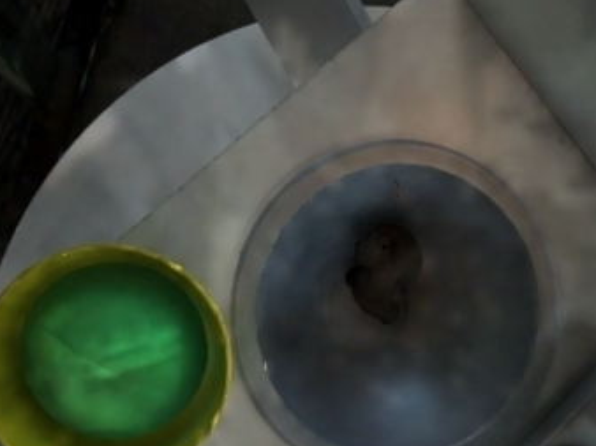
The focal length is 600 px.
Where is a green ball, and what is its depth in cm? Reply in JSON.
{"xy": [92, 344], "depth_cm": 18.3}
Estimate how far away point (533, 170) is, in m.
0.30
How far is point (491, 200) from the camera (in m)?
0.29
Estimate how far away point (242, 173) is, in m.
0.28
